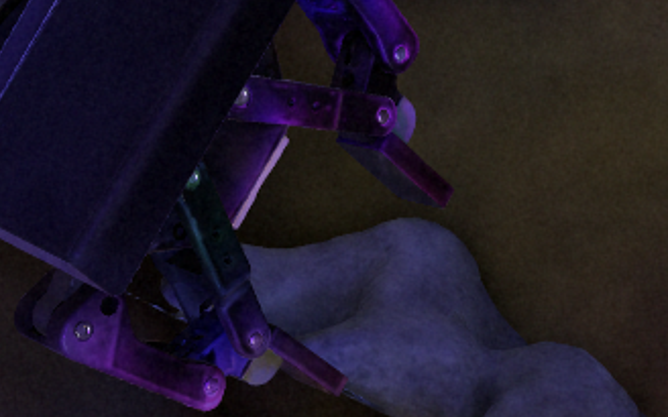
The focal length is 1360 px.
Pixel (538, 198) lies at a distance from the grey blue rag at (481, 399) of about 100 mm.
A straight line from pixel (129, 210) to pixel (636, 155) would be 326 mm long.
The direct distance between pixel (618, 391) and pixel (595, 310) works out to 57 mm.
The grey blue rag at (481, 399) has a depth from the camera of 484 mm.
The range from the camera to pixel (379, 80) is 409 mm.
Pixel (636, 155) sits 534 mm from the camera.
